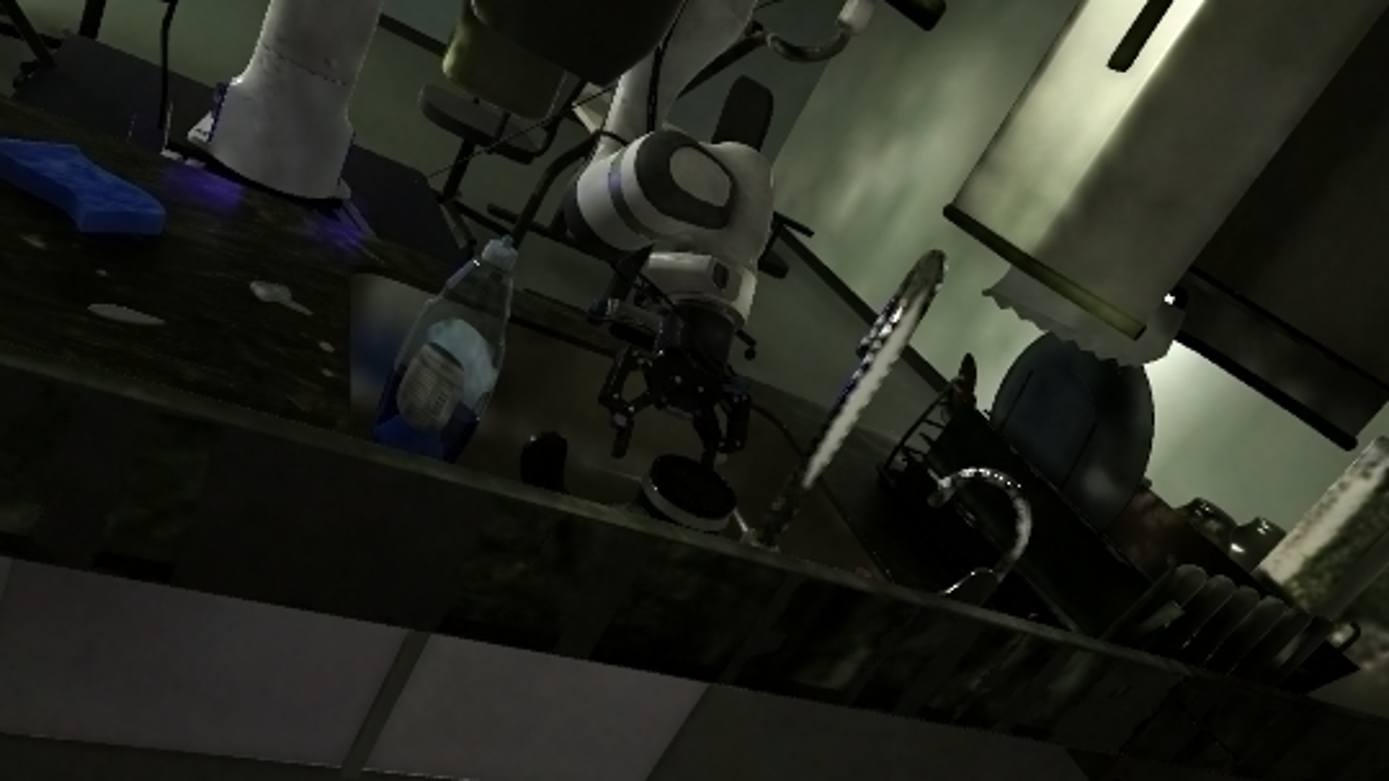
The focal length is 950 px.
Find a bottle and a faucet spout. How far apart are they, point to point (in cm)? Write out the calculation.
Bottle: at (462, 331), depth ~ 88.1 cm
Faucet spout: at (795, 491), depth ~ 65.7 cm
Gap in the image plane ~ 31.8 cm
Depth gap = 88.1 - 65.7 = 22.4 cm
Total distance = sqrt(gap in the image plane**2 + depth gap**2) = sqrt(31.8**2 + 22.4**2) = 38.9 cm
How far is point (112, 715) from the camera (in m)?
1.21
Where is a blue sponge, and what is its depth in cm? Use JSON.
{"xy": [78, 194], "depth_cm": 72.3}
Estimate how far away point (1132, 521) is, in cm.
120.8
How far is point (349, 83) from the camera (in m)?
1.12
